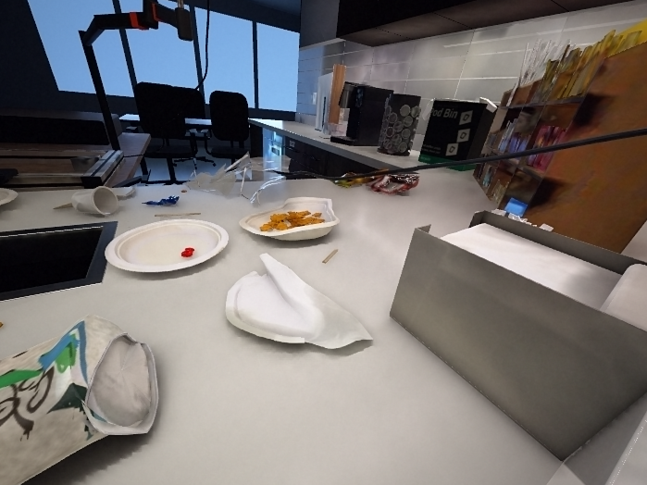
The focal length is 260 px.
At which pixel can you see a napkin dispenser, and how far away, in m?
(497, 318), 0.195 m

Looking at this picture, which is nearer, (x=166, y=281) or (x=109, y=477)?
(x=109, y=477)

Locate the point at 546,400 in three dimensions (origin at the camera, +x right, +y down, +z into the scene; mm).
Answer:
(157, 112, 178)

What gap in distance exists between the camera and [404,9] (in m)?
1.322

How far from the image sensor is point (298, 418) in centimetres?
18.6

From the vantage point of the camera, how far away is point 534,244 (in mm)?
271

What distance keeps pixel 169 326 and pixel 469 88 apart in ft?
5.778

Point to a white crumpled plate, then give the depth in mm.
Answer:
[315, 321], 265 mm

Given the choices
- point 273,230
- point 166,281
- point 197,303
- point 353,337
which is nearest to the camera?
point 353,337

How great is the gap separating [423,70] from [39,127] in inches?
77.65

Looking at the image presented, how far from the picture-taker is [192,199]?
0.559m

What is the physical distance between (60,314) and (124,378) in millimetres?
143

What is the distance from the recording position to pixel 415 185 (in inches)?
28.82

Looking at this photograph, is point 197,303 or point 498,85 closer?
point 197,303

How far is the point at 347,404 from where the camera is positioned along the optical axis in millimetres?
198

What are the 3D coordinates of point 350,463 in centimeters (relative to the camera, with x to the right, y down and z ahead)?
(1.8, 14.7, 16.5)

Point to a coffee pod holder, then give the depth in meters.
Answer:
(395,138), 1.408 meters

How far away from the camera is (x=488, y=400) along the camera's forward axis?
21.4 centimetres

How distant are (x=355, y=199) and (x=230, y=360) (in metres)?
0.525

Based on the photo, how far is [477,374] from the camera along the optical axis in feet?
0.711
